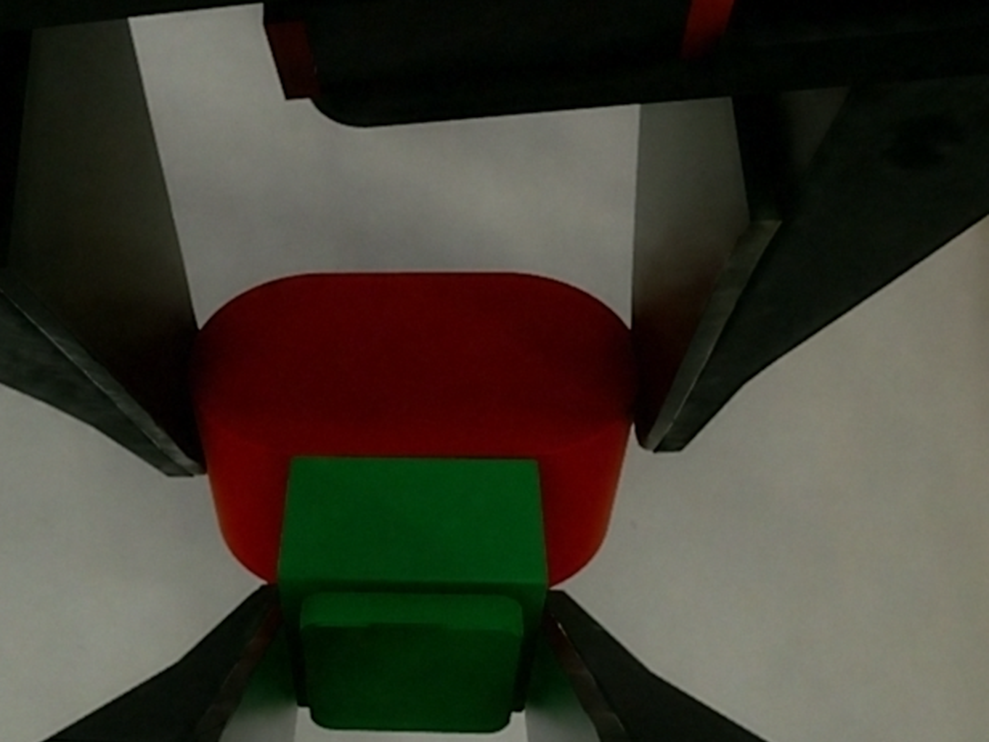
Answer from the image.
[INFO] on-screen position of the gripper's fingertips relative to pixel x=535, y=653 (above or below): above
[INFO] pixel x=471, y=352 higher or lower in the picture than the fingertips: higher
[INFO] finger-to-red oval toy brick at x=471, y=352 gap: 32mm
